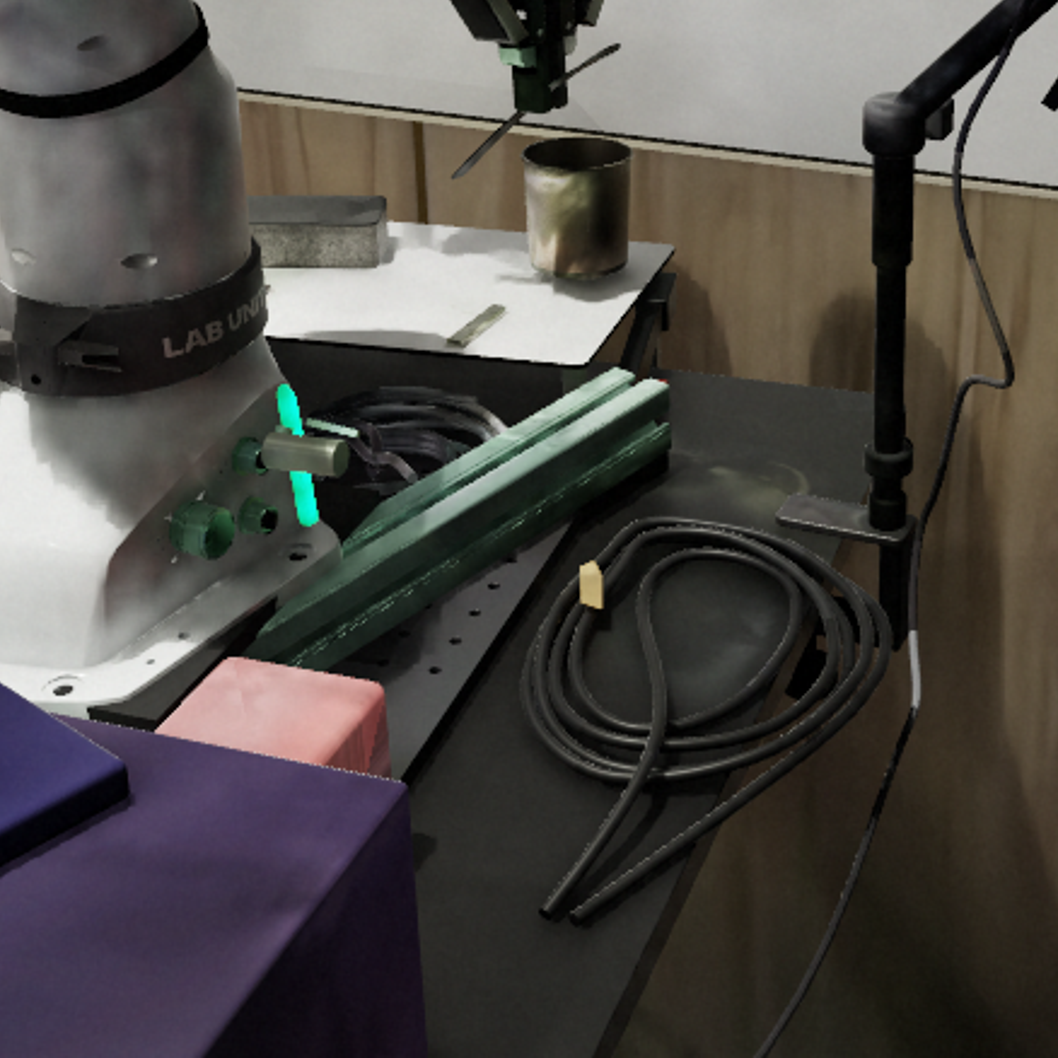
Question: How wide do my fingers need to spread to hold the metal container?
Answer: 0.06 meters

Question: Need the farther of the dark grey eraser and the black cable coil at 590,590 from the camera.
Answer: The dark grey eraser

